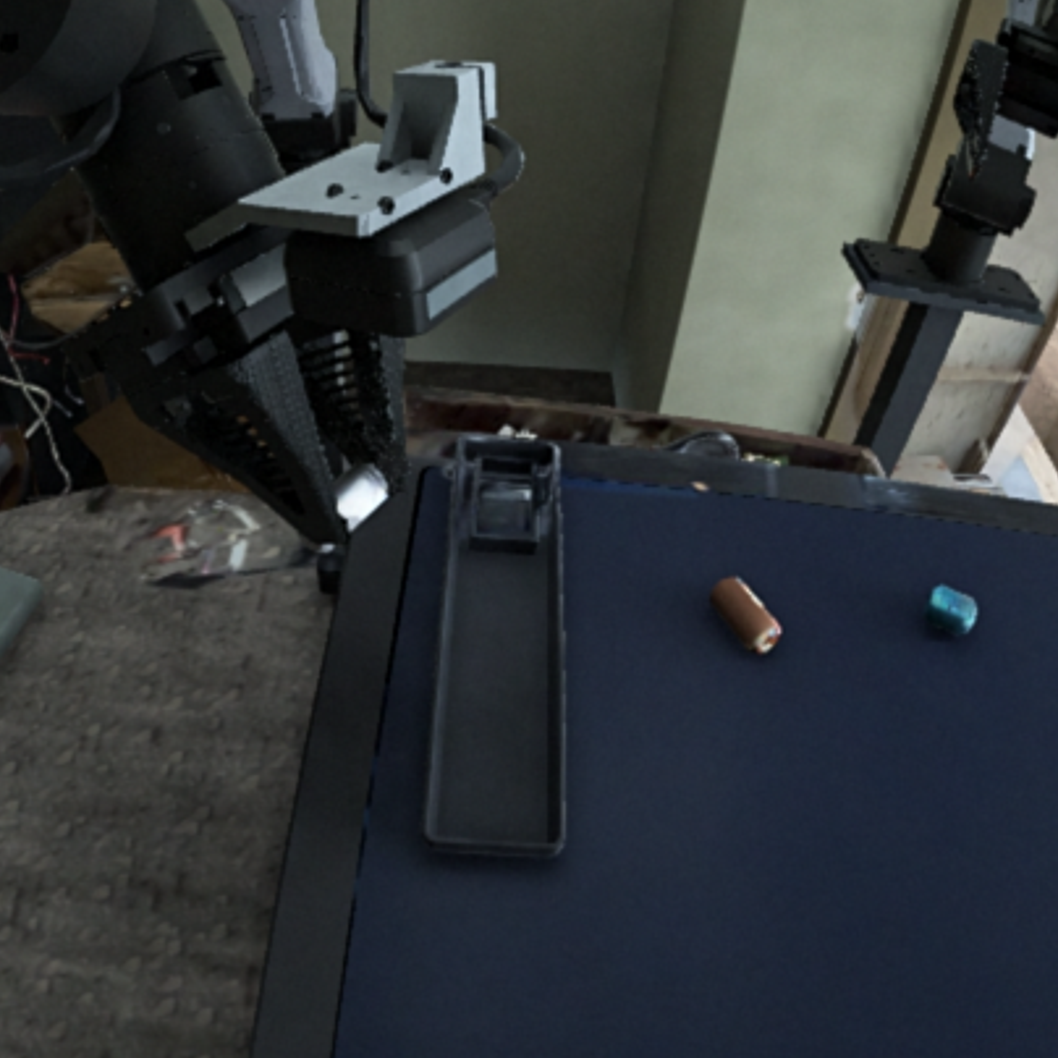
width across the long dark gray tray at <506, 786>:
0.048 m.
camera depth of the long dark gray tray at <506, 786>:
0.311 m.
